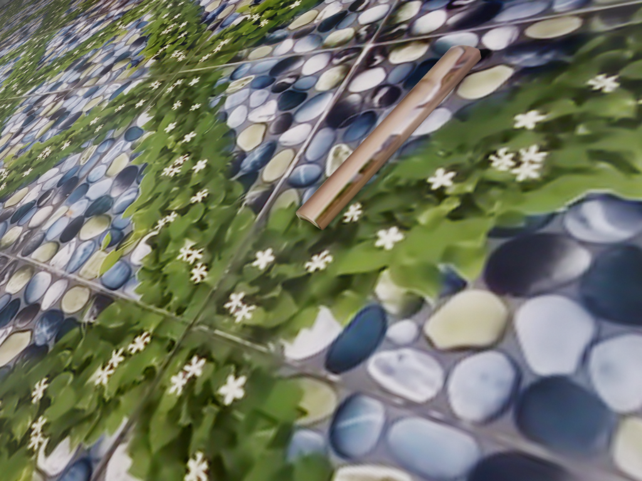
- How much farther from the camera is the point at (172,29) than the point at (521,354)?
A) 0.72 m
B) 0.48 m
- A)
- In terms of depth, which comes first from the camera: the point at (35,76) or the point at (230,114)?
A) the point at (35,76)
B) the point at (230,114)
- B)
- If I drew a straight line from the point at (230,114) to the point at (88,5), how long would it be?
A) 1.44 m
B) 2.59 m
- A)
